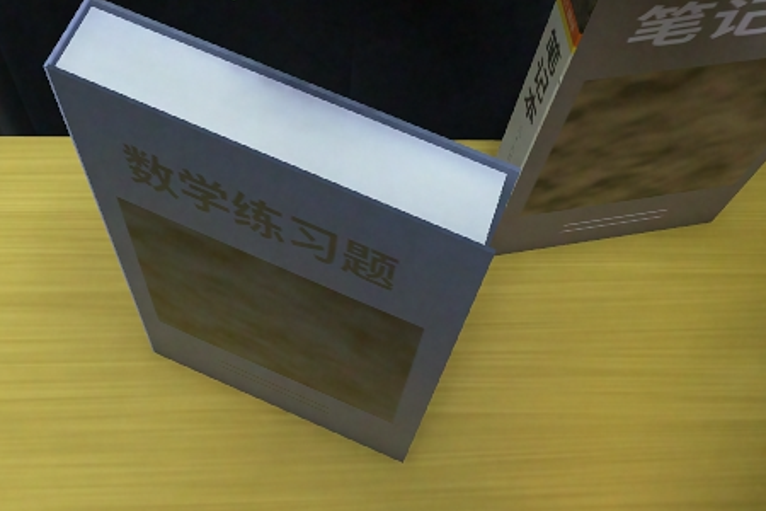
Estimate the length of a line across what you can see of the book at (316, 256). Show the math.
Physical span ≈ 16.6 cm
Opposite edges: (80, 161), (466, 317)
Apparent span = √((466 − 80)² + (317 − 161)²) = 416 px
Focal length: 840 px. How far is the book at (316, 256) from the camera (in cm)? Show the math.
Distance = focal length × physical span ÷ apparent span = 840 × 16.6 ÷ 416 = 33.5 cm
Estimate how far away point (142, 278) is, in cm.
42.0
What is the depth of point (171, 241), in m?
0.37
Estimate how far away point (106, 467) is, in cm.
49.0
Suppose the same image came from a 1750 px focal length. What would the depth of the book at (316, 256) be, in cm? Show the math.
Distance = focal length × physical span ÷ apparent span = 1750 × 16.6 ÷ 416 = 69.8 cm
